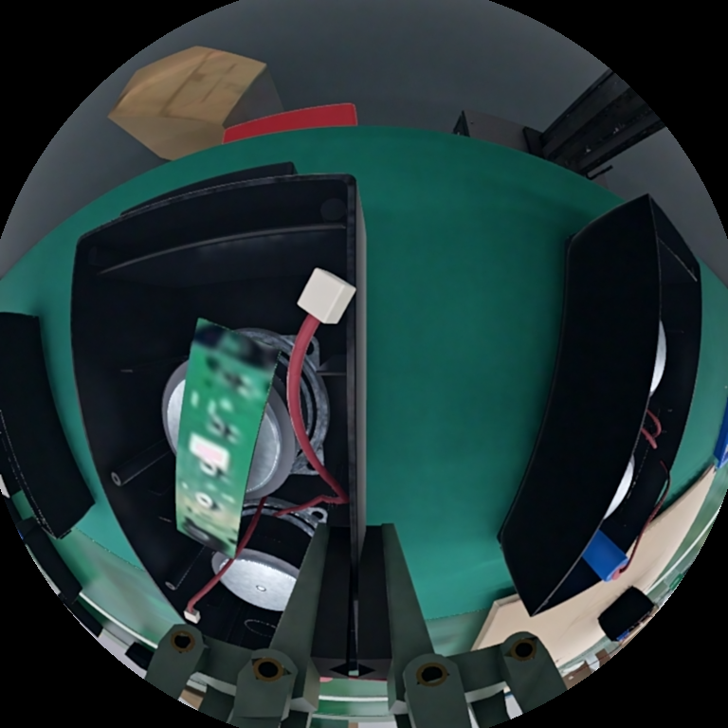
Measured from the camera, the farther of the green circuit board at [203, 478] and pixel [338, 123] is pixel [338, 123].
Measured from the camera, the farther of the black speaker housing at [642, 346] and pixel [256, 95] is pixel [256, 95].
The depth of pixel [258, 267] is 8.2 centimetres.
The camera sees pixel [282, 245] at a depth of 6.1 centimetres.
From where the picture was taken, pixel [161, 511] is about 7.9 centimetres away.
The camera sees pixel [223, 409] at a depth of 6.5 centimetres.
